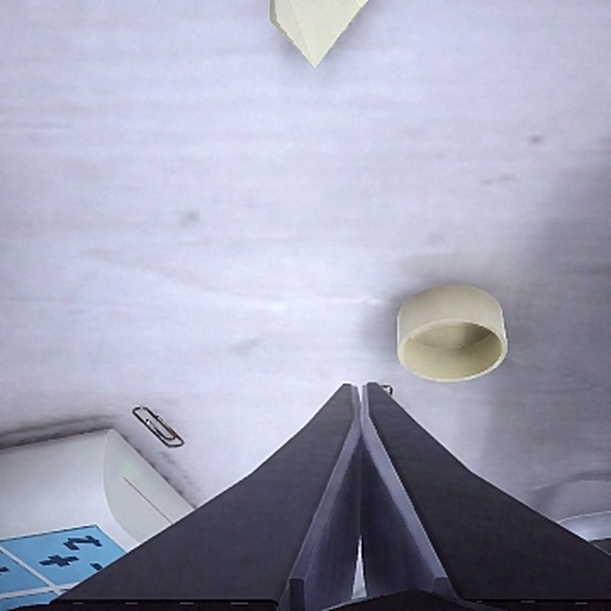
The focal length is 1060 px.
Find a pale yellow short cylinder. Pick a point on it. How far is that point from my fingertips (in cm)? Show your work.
Where the fingertips would meet: at (355, 408), depth ≈ 17.2 cm
Pale yellow short cylinder: at (438, 321), depth ≈ 28.3 cm
Forward = object depth - fingertip depth = 28.3 - 17.2 = 11.1 cm
Right of the fingertips ≈ 2.4 cm
Down from the fingertips ≈ -1.2 cm
Total distance = √(forward² + right² + down²) = √(11.1² + 2.4² + (-1.2)²) = 11.4 cm
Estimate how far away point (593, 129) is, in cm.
24.5
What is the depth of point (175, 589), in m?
0.099
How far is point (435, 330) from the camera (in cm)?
30.3
